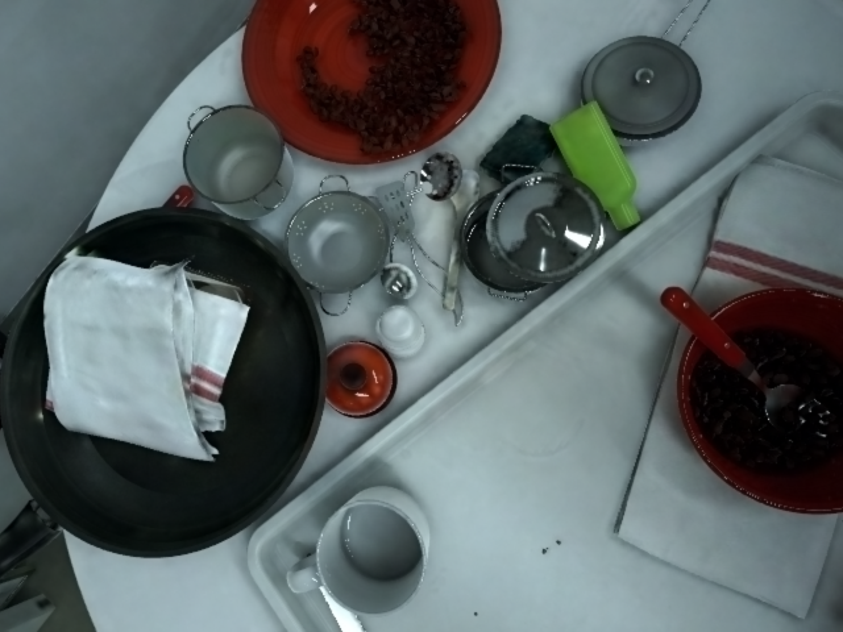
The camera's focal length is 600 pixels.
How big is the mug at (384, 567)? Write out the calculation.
True size ≈ 8.1 cm
Edges: (325, 523), (417, 593)
Apparent size = √((417 - 325)² + (593 - 523)²) = 116 px
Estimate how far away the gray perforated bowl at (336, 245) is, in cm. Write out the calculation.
True size ≈ 9.7 cm
Edges: (296, 211), (373, 277)
Apparent size = √((373 - 296)² + (277 - 211)²) = 101 px
Depth = focal length × true size / apparent size = 600 × 9.7 / 101 = 57.6 cm
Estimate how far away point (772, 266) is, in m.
0.497
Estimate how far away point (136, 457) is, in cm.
57.8
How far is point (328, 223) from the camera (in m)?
0.576
